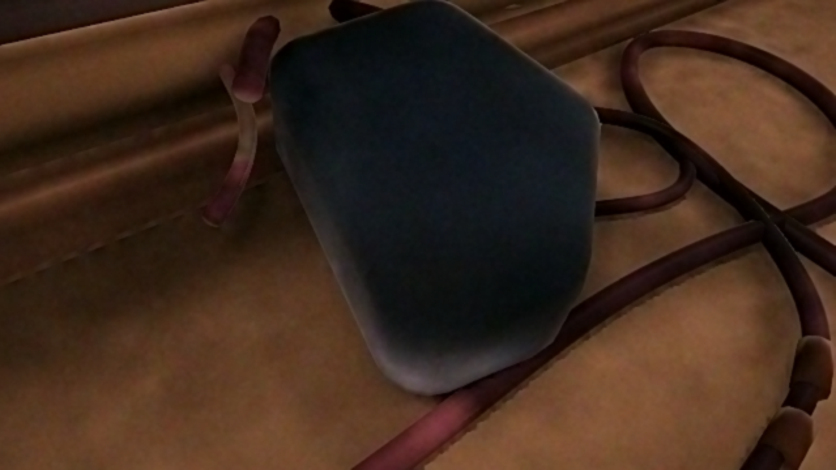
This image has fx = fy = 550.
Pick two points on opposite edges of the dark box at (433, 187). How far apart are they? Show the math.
True span ≈ 14.4 cm
Endpoints: (318, 241), (596, 112)
Span in pixels = √((596 − 318)² + (241 − 112)²) = 306 px
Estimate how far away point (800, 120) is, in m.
0.415
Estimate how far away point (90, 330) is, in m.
0.244
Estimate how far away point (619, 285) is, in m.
0.270
